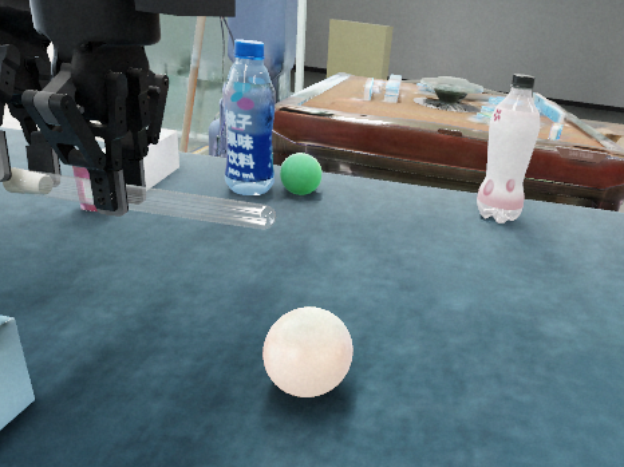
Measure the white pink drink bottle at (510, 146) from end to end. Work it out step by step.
Actual span ≈ 18.5 cm
Opposite edges: (497, 221), (521, 89)
Span in the image = √((521 − 497)² + (221 − 89)²) = 134 px
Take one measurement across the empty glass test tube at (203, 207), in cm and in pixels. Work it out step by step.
Actual span ≈ 11.6 cm
Opposite edges: (127, 197), (275, 218)
Span in the image = √((275 − 127)² + (218 − 197)²) = 149 px
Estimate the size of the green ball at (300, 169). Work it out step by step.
Actual span ≈ 6.2 cm
Opposite edges: (300, 152), (300, 195)
Span in the image = 195 − 152 = 43 px
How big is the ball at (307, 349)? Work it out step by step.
Actual span ≈ 6.1 cm
Opposite edges: (307, 307), (307, 397)
Span in the image = 397 − 307 = 90 px
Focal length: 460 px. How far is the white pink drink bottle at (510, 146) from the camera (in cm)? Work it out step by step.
Distance = focal length × actual span / span in the image = 460 × 18.5 / 134 = 63.5 cm
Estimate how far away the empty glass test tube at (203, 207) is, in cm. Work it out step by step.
Distance = focal length × actual span / span in the image = 460 × 11.6 / 149 = 35.8 cm
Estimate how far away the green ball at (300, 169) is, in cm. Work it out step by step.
Distance = focal length × actual span / span in the image = 460 × 6.2 / 43 = 66.3 cm
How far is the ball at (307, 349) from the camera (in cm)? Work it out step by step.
Distance = focal length × actual span / span in the image = 460 × 6.1 / 90 = 31.2 cm
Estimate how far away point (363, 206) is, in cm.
68.7
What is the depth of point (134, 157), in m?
0.369
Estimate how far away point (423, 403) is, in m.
0.348
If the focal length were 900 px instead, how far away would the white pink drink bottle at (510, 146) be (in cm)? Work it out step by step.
Distance = focal length × actual span / span in the image = 900 × 18.5 / 134 = 124.3 cm
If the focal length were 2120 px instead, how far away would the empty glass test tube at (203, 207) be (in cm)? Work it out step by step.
Distance = focal length × actual span / span in the image = 2120 × 11.6 / 149 = 165.0 cm
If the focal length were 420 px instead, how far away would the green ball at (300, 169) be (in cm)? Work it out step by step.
Distance = focal length × actual span / span in the image = 420 × 6.2 / 43 = 60.6 cm
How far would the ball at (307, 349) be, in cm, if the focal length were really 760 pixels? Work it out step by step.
Distance = focal length × actual span / span in the image = 760 × 6.1 / 90 = 51.5 cm
